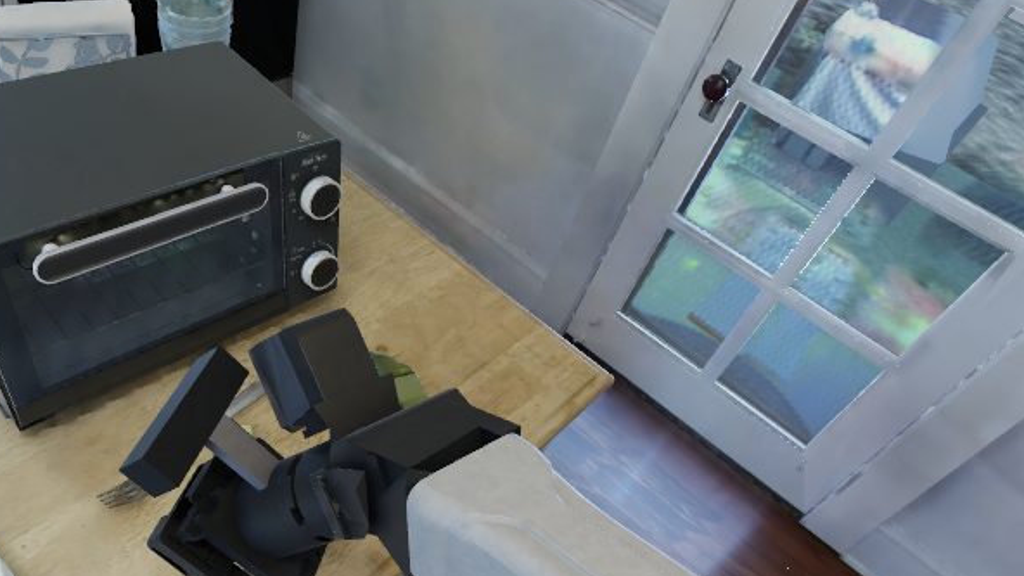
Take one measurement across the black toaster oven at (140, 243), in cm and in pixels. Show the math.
Actual span ≈ 29.1 cm
Endpoints: (70, 69), (186, 356)
Span in pixels = √((186 − 70)² + (356 − 69)²) = 310 px
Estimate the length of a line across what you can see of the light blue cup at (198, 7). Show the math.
Actual span ≈ 9.6 cm
Endpoints: (157, 7), (231, 7)
Span in pixels = 231 − 157 = 74 px
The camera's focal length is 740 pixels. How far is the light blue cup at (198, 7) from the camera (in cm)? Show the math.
Depth = focal length × actual span ÷ span in pixels = 740 × 9.6 ÷ 74 = 96.0 cm
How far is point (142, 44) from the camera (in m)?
1.951
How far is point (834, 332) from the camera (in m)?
1.685
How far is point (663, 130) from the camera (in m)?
1.721
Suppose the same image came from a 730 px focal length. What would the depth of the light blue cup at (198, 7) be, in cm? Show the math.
Depth = focal length × actual span ÷ span in pixels = 730 × 9.6 ÷ 74 = 94.7 cm
